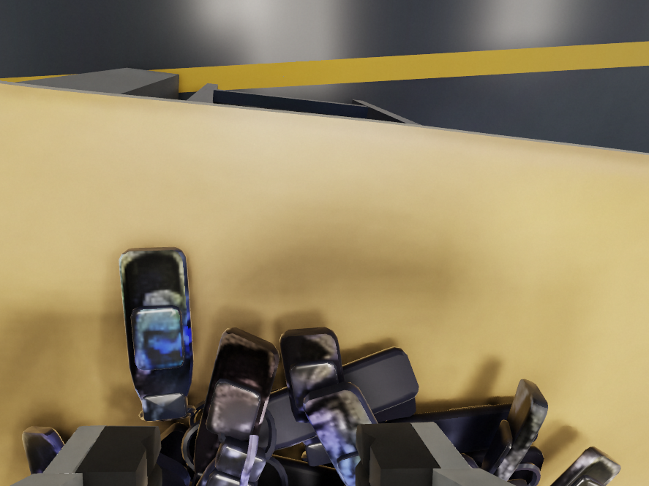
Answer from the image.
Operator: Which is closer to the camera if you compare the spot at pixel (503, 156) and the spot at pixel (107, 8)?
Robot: spot at pixel (503, 156)
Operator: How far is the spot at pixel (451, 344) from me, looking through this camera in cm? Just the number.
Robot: 18.2
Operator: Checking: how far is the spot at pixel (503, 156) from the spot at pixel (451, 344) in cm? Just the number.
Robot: 7.3
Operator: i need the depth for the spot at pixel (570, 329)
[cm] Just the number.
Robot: 18.8
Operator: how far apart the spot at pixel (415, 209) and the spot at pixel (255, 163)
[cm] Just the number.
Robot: 5.6
